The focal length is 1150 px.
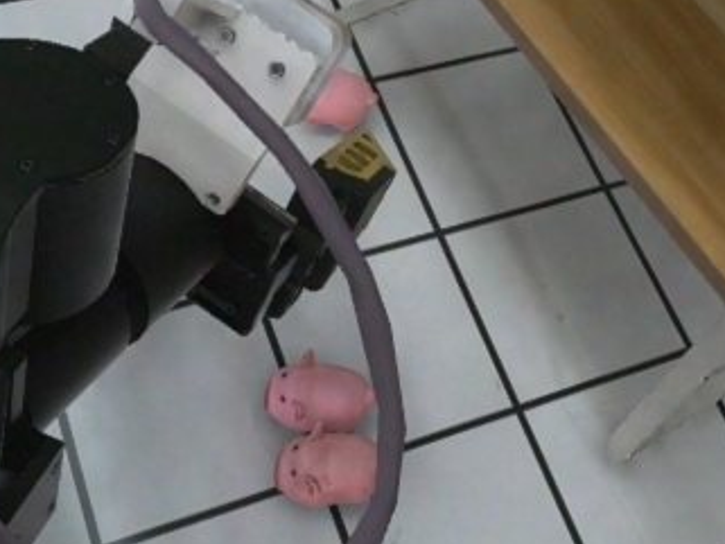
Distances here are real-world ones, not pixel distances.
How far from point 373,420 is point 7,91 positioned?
280 mm

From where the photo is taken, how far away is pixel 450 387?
55.5cm

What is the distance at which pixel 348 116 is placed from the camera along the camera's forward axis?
59.6 cm

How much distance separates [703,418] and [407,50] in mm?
255

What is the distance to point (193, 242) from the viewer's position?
1.326 ft

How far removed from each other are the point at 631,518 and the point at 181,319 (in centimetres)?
22.9

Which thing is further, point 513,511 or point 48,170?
point 513,511

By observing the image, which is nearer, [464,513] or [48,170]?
[48,170]

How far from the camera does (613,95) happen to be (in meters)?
0.444

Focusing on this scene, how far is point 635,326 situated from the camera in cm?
58.4

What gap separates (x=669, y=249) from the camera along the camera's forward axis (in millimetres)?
608

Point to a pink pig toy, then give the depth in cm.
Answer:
(342, 409), 51.7 cm

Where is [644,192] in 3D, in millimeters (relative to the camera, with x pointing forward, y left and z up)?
(432, -107, 30)

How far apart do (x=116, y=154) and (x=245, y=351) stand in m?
0.257

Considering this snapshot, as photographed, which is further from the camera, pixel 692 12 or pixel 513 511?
pixel 513 511

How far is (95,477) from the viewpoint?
1.686 ft

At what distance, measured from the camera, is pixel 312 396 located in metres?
0.516

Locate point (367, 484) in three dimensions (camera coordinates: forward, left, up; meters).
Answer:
(0.505, -0.002, -0.091)
